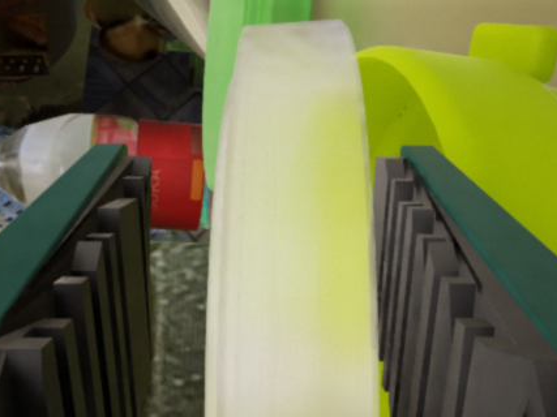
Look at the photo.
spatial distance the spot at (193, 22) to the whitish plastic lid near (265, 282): 42.5 cm
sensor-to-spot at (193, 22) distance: 46.4 cm
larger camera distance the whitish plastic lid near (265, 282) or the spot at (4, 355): the whitish plastic lid near (265, 282)
